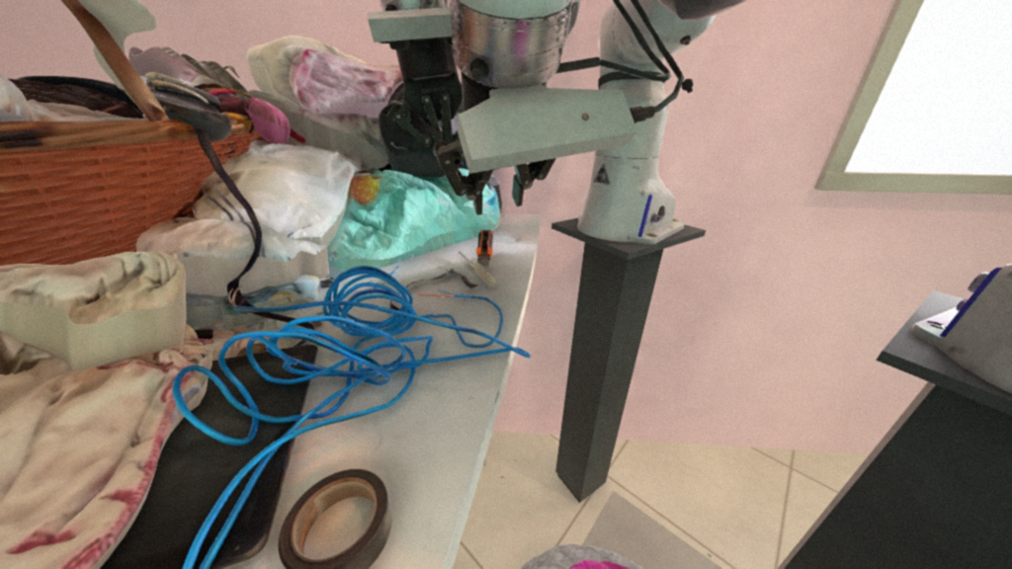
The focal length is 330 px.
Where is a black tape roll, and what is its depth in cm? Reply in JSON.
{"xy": [374, 534], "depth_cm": 17.2}
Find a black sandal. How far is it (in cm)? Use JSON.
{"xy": [204, 119], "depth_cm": 34.5}
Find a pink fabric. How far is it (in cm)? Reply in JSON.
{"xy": [321, 76], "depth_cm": 50.2}
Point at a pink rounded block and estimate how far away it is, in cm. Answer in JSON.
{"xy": [265, 116], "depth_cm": 44.5}
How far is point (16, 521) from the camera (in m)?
0.17
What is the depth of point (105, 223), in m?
0.33
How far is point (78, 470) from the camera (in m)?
0.19
